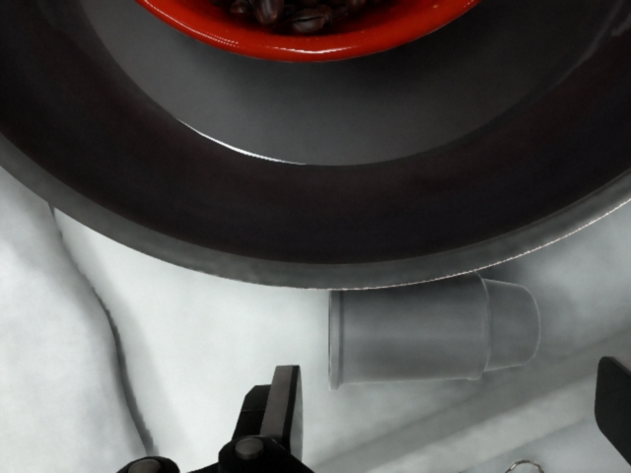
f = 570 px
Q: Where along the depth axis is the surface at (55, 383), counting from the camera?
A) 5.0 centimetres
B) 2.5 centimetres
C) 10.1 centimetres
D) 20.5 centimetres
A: D
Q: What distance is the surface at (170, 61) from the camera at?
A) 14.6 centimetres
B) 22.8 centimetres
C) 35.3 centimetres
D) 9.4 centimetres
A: B
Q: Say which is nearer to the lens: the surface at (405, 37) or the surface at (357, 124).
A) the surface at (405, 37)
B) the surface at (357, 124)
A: A
